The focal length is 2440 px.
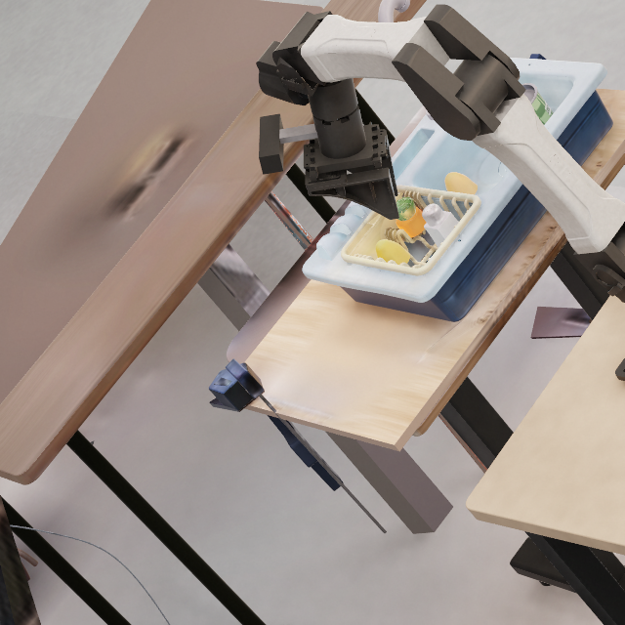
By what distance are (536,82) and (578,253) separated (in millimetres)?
443

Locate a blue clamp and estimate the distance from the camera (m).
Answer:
(244, 383), 3.077 m

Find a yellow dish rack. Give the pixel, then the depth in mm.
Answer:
(366, 236), 3102 mm

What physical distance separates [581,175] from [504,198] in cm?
26.8

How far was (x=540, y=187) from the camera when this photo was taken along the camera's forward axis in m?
2.726

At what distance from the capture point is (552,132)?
302.0 centimetres

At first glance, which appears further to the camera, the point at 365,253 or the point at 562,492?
the point at 365,253

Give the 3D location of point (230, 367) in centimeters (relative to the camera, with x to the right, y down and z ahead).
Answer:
(-10.4, 7.0, 310.7)

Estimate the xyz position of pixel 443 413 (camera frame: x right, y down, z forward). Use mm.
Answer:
(180, 138, 3334)

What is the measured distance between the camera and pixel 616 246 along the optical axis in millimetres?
2751

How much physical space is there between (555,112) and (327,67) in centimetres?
38.1

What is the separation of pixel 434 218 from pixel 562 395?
295 mm

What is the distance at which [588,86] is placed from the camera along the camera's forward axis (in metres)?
3.045

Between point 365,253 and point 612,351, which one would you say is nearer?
point 612,351

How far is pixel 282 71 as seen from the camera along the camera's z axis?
284.9 cm

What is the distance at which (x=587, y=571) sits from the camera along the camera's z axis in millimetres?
2856

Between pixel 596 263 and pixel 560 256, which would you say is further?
pixel 560 256

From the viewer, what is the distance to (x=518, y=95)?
8.810ft

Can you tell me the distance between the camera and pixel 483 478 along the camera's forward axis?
9.331 ft
